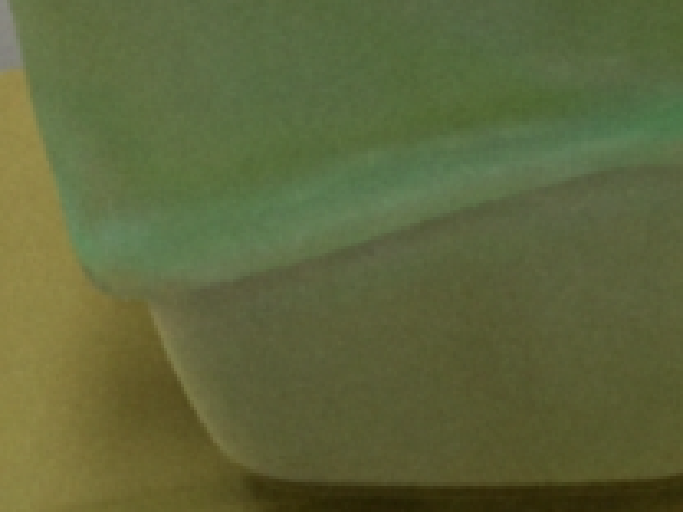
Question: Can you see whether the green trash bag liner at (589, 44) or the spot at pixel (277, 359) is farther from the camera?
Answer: Looking at the green trash bag liner at (589, 44) and the spot at pixel (277, 359), the one further back is the spot at pixel (277, 359).

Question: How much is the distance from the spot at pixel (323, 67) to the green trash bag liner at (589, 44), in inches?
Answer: From the spot at pixel (323, 67) to the green trash bag liner at (589, 44) it is 2.5 inches.

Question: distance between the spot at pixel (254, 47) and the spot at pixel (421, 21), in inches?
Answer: The spot at pixel (254, 47) and the spot at pixel (421, 21) sit about 1.7 inches from each other.

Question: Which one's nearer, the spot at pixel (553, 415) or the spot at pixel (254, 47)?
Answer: From the camera's viewpoint, the closer of the spot at pixel (553, 415) and the spot at pixel (254, 47) is the spot at pixel (254, 47).

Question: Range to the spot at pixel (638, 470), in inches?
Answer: Measured from the camera, the spot at pixel (638, 470) is 27.5 inches away.

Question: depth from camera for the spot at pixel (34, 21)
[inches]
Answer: The photo places the spot at pixel (34, 21) at a depth of 22.2 inches.

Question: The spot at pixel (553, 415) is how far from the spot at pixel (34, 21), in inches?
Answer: In the real scene, the spot at pixel (34, 21) and the spot at pixel (553, 415) are separated by 8.1 inches, point to point.

